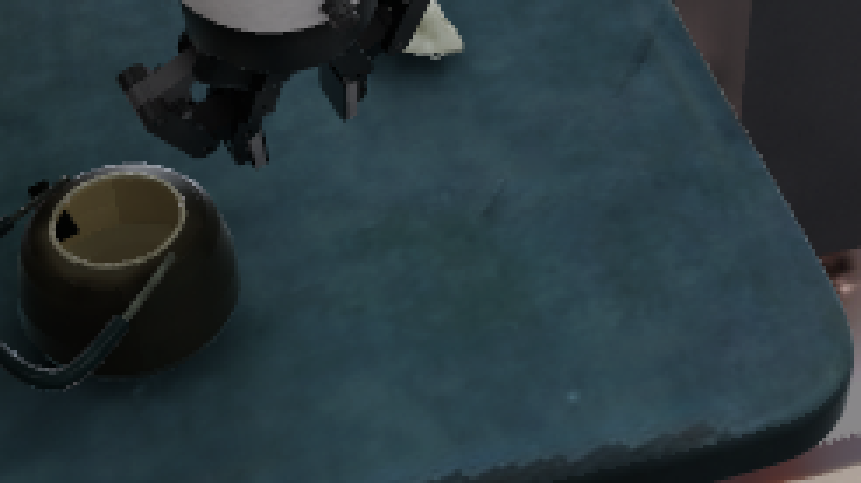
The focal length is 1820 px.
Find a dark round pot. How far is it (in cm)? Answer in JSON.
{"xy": [134, 281], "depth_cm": 73.4}
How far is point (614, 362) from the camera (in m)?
0.771
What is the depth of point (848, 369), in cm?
77.3
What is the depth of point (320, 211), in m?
0.840
